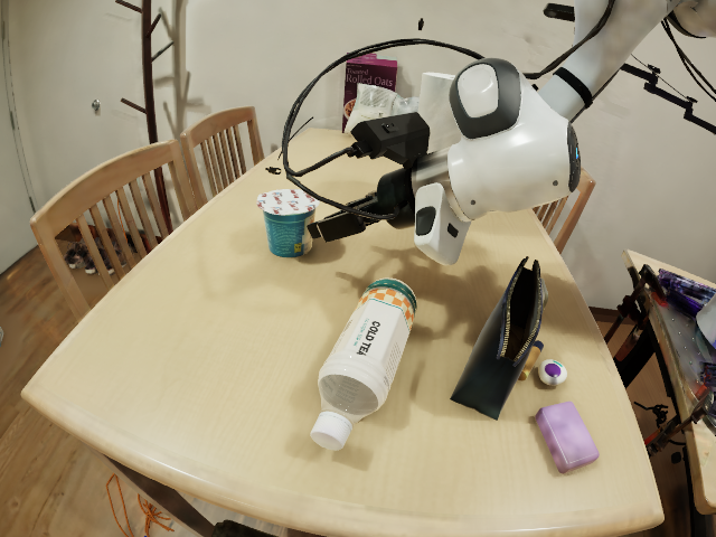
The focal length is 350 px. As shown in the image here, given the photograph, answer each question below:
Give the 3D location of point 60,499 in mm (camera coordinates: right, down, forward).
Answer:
(-969, 754, 664)

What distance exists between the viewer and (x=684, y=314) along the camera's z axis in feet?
1.62

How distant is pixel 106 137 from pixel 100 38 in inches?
21.18

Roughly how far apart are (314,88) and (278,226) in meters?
0.98

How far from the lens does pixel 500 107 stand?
0.29 m

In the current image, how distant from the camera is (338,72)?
119.6 centimetres

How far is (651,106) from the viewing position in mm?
1017

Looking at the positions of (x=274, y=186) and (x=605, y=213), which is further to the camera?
(x=605, y=213)

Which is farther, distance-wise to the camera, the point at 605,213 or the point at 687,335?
the point at 605,213

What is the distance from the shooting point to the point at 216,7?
3.495 feet

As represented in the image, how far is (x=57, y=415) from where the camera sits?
0.26 metres

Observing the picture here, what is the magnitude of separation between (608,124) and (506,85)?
1.29 metres

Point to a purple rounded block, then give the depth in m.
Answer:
[562, 431], 0.287 m

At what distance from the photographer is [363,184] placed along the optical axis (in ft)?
2.73

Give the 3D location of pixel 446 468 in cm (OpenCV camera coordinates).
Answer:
(8.2, 18.4, 27.9)

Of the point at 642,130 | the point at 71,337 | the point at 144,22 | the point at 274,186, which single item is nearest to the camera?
the point at 71,337

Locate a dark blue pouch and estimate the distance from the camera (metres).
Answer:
(481, 375), 0.306 metres

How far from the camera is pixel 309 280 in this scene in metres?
0.50

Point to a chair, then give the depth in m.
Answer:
[197,131], 0.902 m

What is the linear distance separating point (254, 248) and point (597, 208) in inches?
59.33
